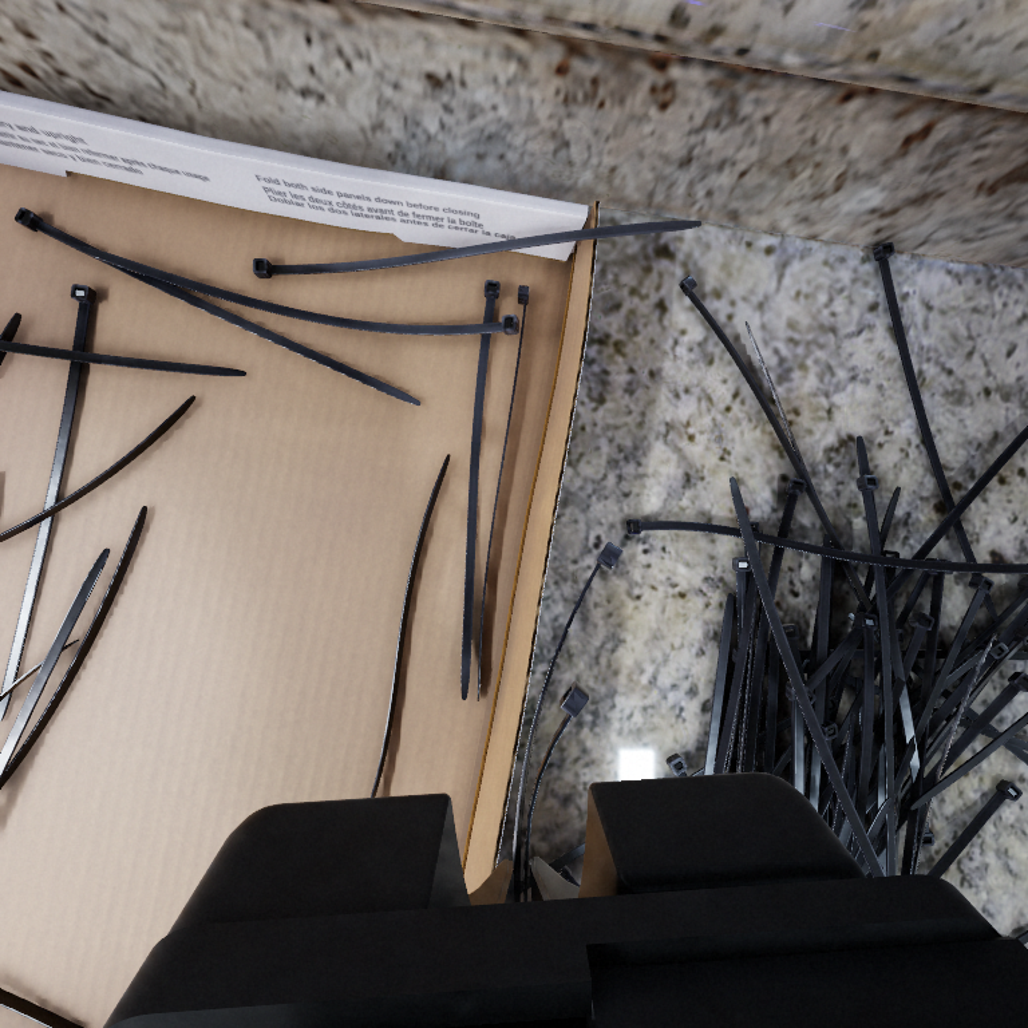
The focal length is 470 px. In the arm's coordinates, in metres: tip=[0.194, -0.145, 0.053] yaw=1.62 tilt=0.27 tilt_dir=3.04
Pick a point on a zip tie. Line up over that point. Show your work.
Zip tie: at (392, 696)
Where the gripper would land: (510, 779)
Error right in the image: about -0.051 m
Error up in the image: about 0.023 m
Image right, in the arm's axes = (cos(yaw), sin(yaw)) = (cos(1.62), sin(1.62)) = (-0.049, 0.999)
Image up, in the arm's axes = (-sin(yaw), cos(yaw)) = (-0.999, -0.049)
Move = error right * image right + error up * image up = -0.051 * (-0.049, 0.999) + 0.023 * (-0.999, -0.049) = (-0.020, -0.052) m
New position = tip + move = (0.194, -0.145) + (-0.020, -0.052) = (0.174, -0.197) m
Distance to move = sqrt((-0.020)^2 + (-0.052)^2) = 0.056 m
Lined up already (within 0.02 m)? 0.056 >= 0.02, so no
